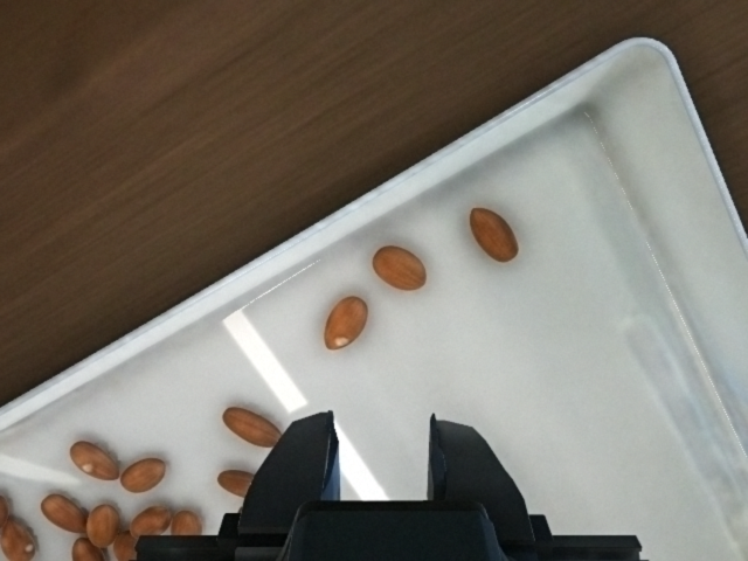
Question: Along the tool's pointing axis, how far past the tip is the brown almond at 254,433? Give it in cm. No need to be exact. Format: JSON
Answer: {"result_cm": 5}

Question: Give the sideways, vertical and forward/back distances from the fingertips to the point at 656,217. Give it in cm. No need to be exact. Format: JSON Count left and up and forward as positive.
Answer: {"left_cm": -8, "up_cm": 5, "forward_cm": 5}

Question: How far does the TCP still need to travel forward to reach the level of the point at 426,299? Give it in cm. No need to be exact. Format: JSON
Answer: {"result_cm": 6}

